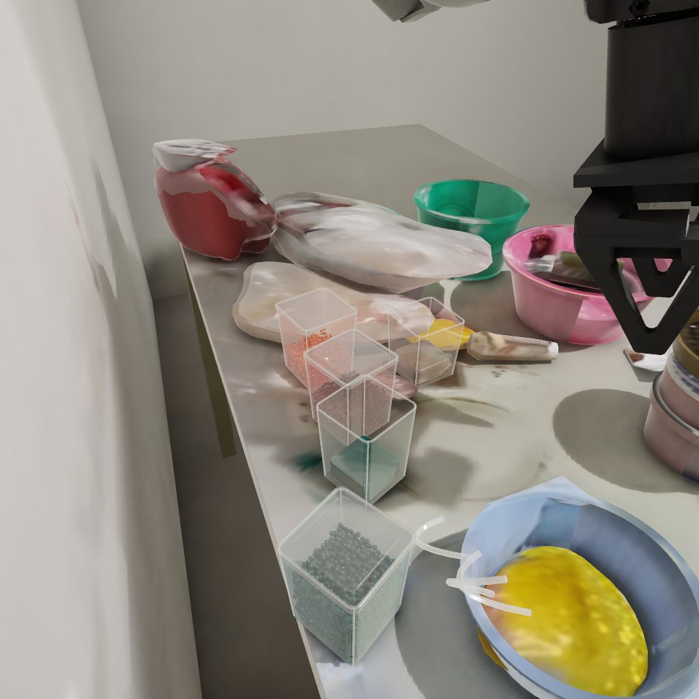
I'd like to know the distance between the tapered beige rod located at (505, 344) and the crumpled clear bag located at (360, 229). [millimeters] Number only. 198
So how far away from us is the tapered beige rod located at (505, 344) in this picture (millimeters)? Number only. 480
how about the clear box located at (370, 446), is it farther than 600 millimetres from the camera No
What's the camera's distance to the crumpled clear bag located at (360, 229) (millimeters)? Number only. 572
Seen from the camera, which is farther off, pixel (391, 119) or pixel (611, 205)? pixel (391, 119)
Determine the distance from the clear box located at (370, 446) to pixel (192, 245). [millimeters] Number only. 432
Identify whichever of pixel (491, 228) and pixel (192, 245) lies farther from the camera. pixel (192, 245)
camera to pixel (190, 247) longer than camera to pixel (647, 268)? Yes
